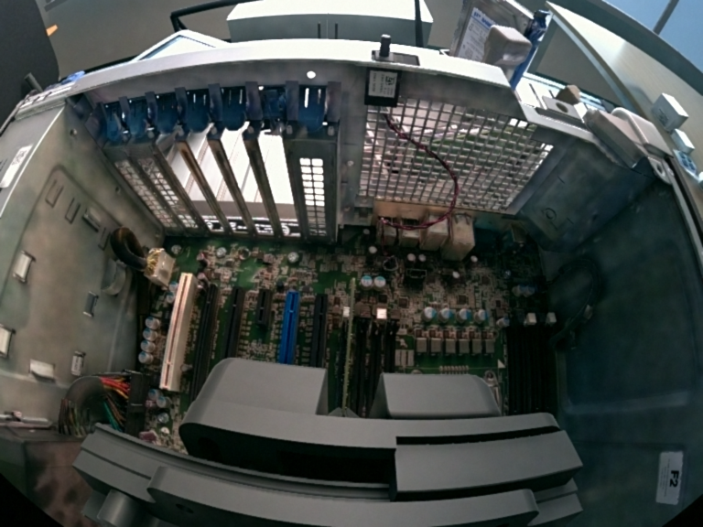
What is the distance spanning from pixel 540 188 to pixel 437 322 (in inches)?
4.70

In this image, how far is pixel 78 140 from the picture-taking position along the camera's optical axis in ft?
0.408

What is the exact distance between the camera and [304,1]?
115.9 centimetres

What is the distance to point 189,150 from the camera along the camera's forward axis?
5.89 inches

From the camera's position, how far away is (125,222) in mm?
185

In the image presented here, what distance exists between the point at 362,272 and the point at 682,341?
0.217 m

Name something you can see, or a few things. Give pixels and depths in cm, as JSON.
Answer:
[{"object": "green ram module", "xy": [347, 368], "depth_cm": 14.0}]

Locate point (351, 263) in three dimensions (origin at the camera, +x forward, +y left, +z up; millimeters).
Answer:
(237, 0, 0)

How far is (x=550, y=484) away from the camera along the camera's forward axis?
33 millimetres

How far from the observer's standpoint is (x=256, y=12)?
1.103m

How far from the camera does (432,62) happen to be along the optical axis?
0.365 ft

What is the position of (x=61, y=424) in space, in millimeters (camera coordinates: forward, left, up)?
(102, 153, -85)

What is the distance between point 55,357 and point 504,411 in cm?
29.3

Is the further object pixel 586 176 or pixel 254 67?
pixel 586 176

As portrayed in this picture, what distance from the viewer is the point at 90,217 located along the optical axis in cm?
14.6

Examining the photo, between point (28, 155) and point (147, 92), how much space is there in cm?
7.3

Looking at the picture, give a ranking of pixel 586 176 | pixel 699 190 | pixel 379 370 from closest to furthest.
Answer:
pixel 586 176
pixel 379 370
pixel 699 190

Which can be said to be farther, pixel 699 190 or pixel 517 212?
pixel 699 190
